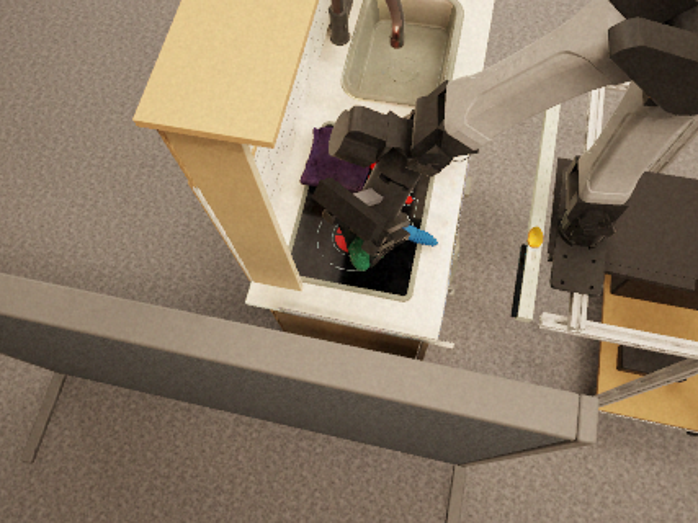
- Any idea how far the surface at [69, 121] is from the surface at [116, 10]?
- 0.440m
- Any idea how far the surface at [414, 334] is from the surface at [402, 214]?
- 0.170m
- Any idea how far the surface at [661, 169] is from the surface at [625, 138]?
- 0.669m
- Does the surface at [116, 10] appear deeper in the image than the surface at [402, 214]?
- Yes
- So how far away from us is the surface at [22, 157] in this picture?
- 1.711m
